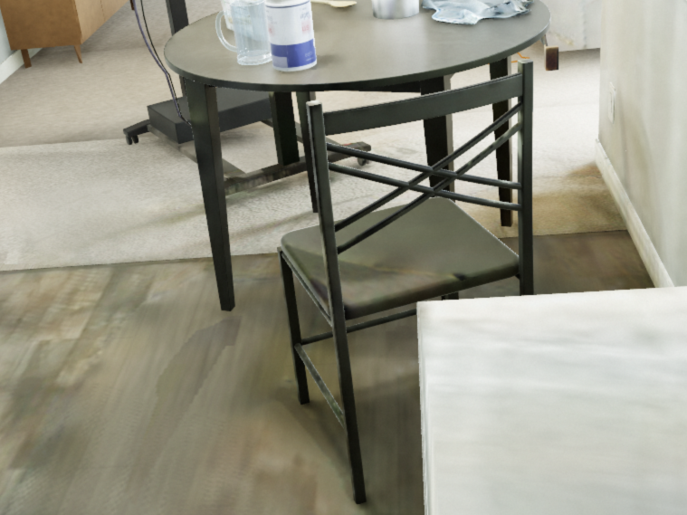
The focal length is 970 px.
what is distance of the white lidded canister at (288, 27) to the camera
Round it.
Roughly 2.3 meters
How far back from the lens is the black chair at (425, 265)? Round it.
Roughly 2.0 meters
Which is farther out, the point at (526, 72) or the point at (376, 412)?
The point at (376, 412)
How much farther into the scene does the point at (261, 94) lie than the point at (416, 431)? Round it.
Roughly 1.9 meters
